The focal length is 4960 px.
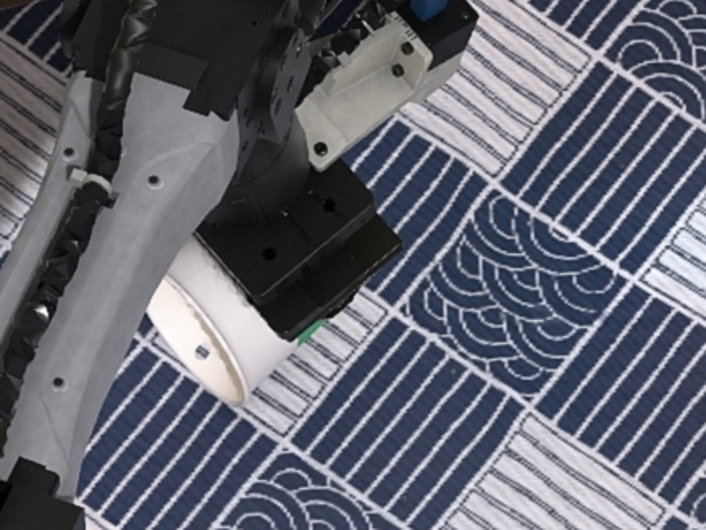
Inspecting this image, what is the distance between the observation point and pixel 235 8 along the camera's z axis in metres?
1.839

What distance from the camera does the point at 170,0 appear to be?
184.0cm

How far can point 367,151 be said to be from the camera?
86.63 inches

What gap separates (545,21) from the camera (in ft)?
7.268

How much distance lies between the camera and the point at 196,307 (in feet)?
6.888

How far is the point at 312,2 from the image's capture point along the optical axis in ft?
6.337

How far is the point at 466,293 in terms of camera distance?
85.59 inches

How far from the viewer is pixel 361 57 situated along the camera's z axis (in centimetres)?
200.5

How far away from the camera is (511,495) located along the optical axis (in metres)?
2.142
